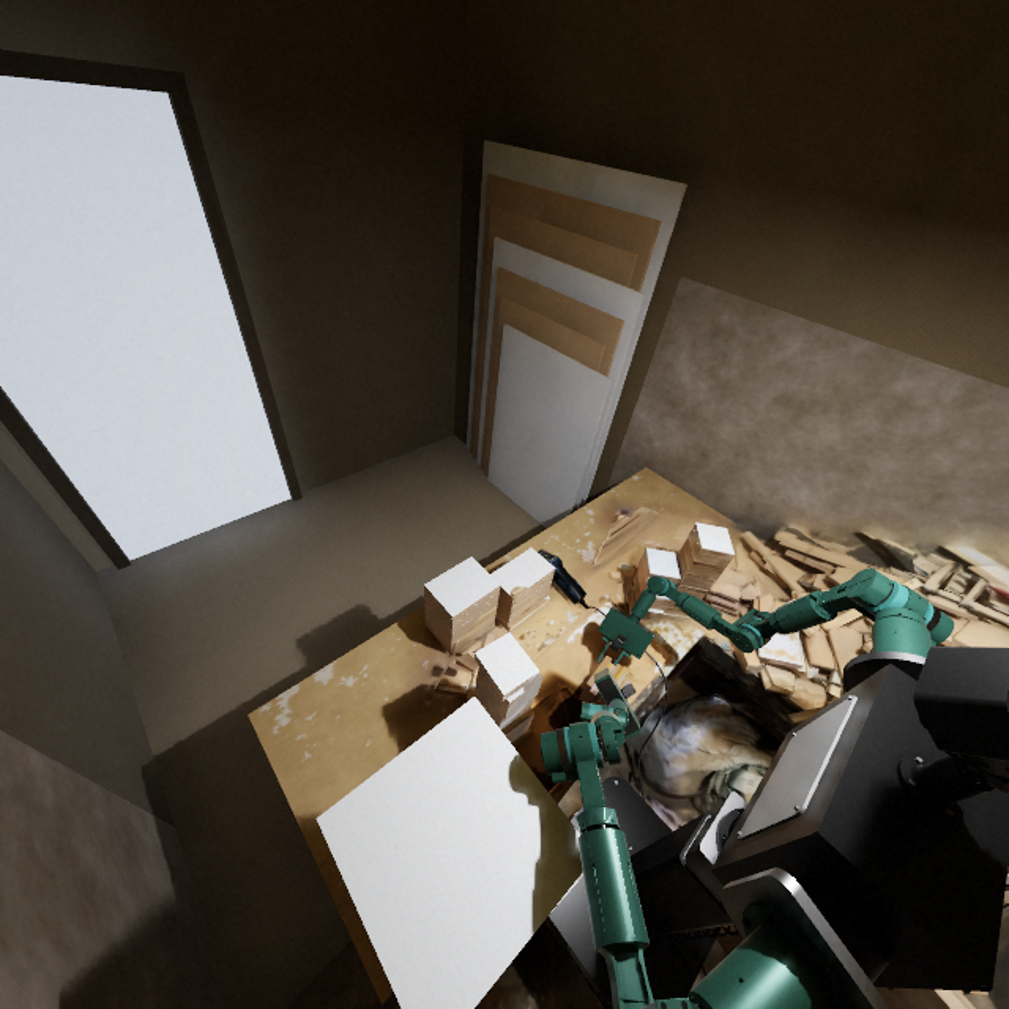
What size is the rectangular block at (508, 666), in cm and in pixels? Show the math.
Real span ≈ 12.3 cm
Opposite edges: (492, 641), (521, 685)
Apparent span = sqrt((521 - 492)^2 + (685 - 641)^2) = 53 px
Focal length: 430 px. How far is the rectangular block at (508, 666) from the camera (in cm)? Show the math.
Depth = focal length * real span / apparent span = 430 * 12.3 / 53 = 99.8 cm
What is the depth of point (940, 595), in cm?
139.6
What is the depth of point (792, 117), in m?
1.383
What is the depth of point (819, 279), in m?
1.493
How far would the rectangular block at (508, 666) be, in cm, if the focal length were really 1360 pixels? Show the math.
Depth = focal length * real span / apparent span = 1360 * 12.3 / 53 = 315.6 cm
